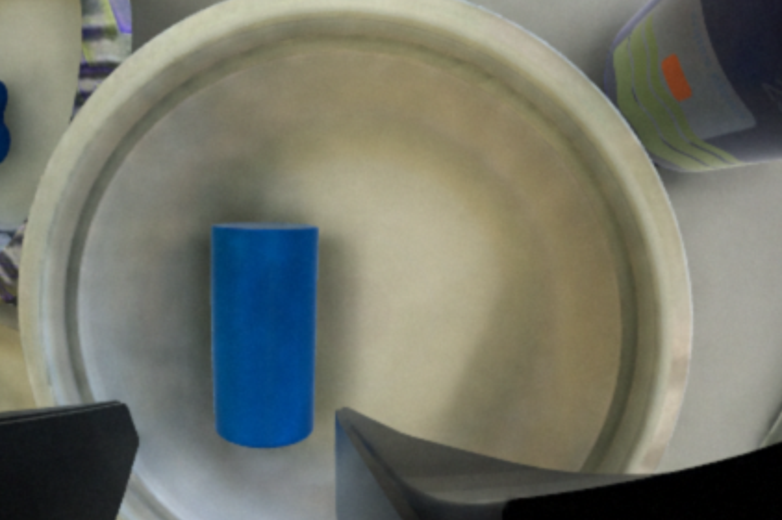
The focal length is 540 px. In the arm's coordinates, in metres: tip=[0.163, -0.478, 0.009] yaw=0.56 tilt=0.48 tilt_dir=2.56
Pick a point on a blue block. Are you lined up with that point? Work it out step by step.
Blue block: at (280, 398)
Where the gripper would land: (291, 359)
Offset right in the picture ≈ -0.003 m
Offset up in the picture ≈ -0.010 m
Picture right, in the arm's axes = (cos(yaw), sin(yaw)) = (cos(0.56), sin(0.56)) = (0.847, 0.531)
Picture up, in the arm's axes = (-sin(yaw), cos(yaw)) = (-0.531, 0.847)
Move = offset right × picture right + offset up × picture up = -0.003 × (0.847, 0.531) + (-0.010) × (-0.531, 0.847) = (0.003, -0.010) m
Target = tip + move = (0.163, -0.478) + (0.003, -0.010) = (0.166, -0.488) m
Distance to move = √(0.003² + (-0.010)²) = 0.010 m
Lined up (within 0.02 m)? 0.010 < 0.02, so yes
